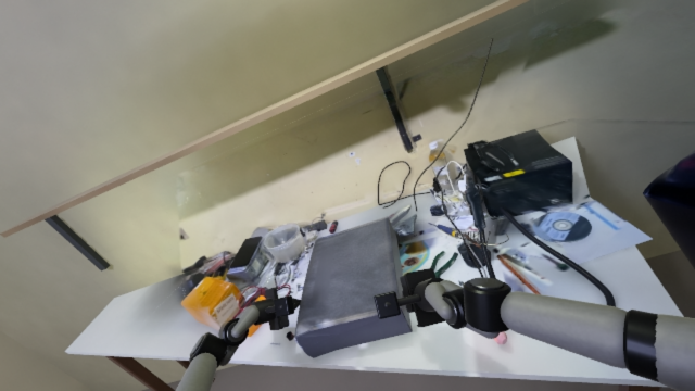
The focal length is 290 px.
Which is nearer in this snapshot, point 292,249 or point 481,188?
point 481,188

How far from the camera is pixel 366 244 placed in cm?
84.7

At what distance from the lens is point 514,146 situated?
881 mm

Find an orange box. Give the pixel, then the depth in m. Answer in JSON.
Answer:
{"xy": [212, 310], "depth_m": 0.895}

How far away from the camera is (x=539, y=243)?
699mm

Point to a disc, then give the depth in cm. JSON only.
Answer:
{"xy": [571, 226], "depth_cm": 72.7}

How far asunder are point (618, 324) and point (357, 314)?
0.456m

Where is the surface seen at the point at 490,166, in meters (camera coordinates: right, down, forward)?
(0.404, -0.081, 0.820)

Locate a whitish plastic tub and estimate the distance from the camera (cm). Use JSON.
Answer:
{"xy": [286, 249], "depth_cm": 107.3}

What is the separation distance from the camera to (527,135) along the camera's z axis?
0.914 metres

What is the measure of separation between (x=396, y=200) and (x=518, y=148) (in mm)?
451

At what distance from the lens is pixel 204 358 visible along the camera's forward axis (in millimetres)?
591

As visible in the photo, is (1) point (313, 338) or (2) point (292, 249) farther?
(2) point (292, 249)

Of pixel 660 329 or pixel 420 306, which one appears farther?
pixel 420 306

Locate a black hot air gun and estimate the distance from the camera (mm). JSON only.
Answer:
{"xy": [479, 217], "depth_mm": 770}

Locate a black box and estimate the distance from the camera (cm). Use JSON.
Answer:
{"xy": [531, 193], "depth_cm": 79.2}

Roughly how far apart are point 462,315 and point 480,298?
6.1cm

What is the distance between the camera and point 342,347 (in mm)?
694

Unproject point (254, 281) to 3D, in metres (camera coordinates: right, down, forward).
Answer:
(-0.339, 0.315, 1.060)

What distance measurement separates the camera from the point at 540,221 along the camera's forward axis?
78.2cm

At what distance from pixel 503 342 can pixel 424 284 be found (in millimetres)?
192

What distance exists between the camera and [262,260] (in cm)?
111.6
